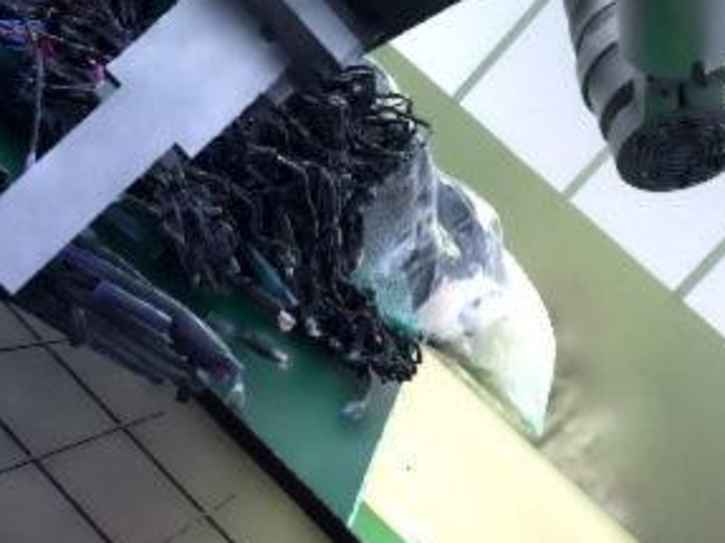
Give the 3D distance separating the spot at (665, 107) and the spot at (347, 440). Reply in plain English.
About 24.2 centimetres apart.

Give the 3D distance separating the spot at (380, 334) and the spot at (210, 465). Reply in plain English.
About 25.4 centimetres apart.

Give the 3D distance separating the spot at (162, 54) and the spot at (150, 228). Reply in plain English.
About 25.2 centimetres apart.

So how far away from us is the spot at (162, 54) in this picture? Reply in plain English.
Roughly 19.2 centimetres from the viewpoint.

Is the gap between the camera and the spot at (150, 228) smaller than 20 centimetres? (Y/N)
N.

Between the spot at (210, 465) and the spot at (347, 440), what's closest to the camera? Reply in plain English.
The spot at (210, 465).

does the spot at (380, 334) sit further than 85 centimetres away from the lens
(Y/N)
N.

